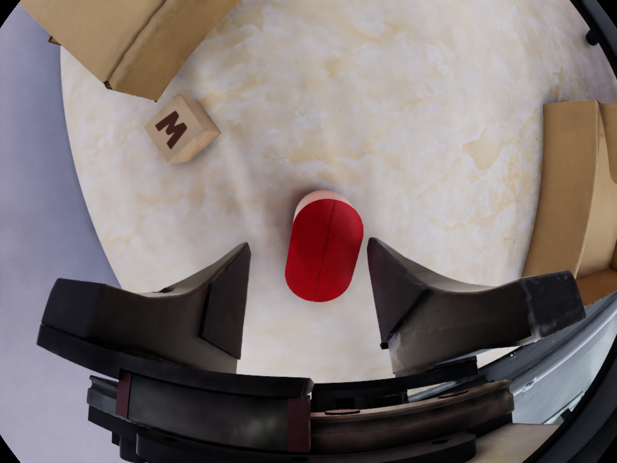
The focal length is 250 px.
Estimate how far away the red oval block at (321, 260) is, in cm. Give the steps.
Physical span: about 6.6 cm
Endpoints: (313, 301), (335, 192)
Span in pixels = sqrt((335 - 313)^2 + (301 - 192)^2) = 111 px
Distance = focal length * physical span / span in pixels = 250 * 6.6 / 111 = 14.9 cm
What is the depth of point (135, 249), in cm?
17.7
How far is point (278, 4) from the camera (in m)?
0.124
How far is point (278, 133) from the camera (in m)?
0.153
